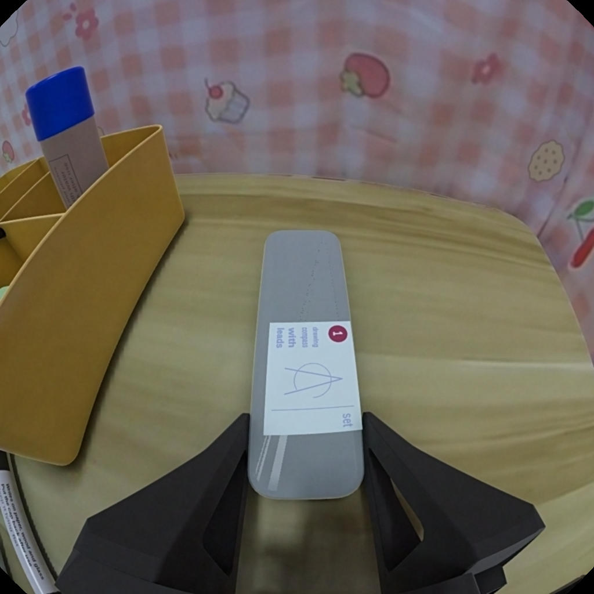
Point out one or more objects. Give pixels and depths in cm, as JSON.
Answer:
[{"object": "grey pencil case", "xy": [292, 359], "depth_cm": 11.1}]

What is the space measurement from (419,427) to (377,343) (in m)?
0.05

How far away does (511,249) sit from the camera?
196 millimetres

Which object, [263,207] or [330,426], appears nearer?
[330,426]

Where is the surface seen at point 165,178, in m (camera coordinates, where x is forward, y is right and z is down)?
(0.165, -0.091, -0.082)

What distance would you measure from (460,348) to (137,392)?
0.18 m

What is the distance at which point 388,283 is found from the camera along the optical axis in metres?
0.17

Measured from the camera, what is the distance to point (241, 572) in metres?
0.07

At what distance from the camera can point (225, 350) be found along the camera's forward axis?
14.2 cm

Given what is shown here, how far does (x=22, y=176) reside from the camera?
0.497ft

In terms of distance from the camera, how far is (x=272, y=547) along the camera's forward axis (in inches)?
3.27

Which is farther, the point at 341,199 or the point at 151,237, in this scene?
the point at 341,199

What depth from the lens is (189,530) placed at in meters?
0.04

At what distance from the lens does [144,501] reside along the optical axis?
0.04 metres

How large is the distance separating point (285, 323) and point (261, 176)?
0.19 metres

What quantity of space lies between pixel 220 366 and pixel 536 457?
0.19 metres

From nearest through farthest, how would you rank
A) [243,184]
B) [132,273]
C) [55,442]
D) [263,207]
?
[55,442] < [132,273] < [263,207] < [243,184]

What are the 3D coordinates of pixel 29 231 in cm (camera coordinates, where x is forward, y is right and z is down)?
(9.8, -14.7, -3.6)
